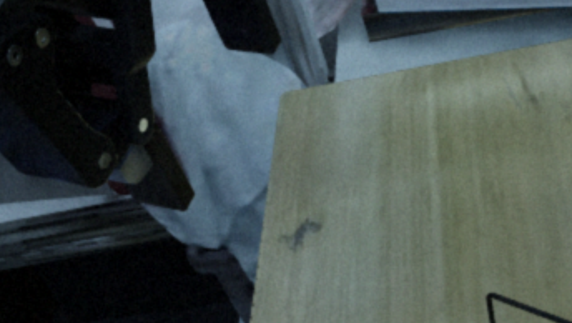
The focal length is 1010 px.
**Question:** Distance of point [345, 95] from the lens in inches?
**Answer:** approx. 38.2 inches

**Question:** Please compute the straight-line distance between point [163, 253] and point [483, 288]. Report lengths in inches.
**Answer:** approx. 44.0 inches

**Question:** What's the 3D distance point [92, 9] to point [326, 55] in inches?
**Answer:** approx. 41.1 inches

